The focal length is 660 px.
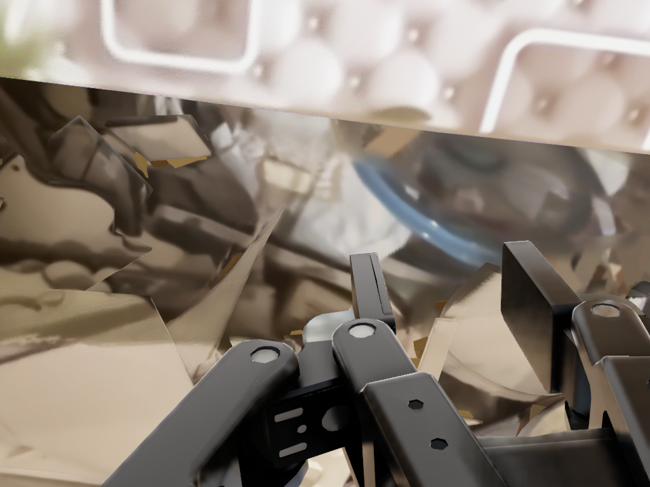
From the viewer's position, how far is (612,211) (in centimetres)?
99.7

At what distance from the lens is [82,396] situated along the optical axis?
0.761 m

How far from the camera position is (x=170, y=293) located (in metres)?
0.913

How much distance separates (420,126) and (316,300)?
23.17 inches

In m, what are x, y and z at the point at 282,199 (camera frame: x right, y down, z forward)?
(-0.063, -0.065, 0.972)

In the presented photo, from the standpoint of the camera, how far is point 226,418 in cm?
10.3

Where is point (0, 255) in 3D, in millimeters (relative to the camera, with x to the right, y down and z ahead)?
(-379, 14, 774)

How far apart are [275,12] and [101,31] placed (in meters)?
0.091

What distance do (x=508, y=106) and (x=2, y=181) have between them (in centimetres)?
59.1

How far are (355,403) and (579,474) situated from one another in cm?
3.6

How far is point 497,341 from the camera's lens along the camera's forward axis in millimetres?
895

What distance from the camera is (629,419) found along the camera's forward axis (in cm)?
9.1

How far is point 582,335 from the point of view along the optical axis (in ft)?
0.392

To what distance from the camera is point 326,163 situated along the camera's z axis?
0.995 m

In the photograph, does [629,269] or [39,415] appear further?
[629,269]

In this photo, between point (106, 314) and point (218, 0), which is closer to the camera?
point (218, 0)

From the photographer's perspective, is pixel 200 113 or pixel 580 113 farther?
pixel 200 113

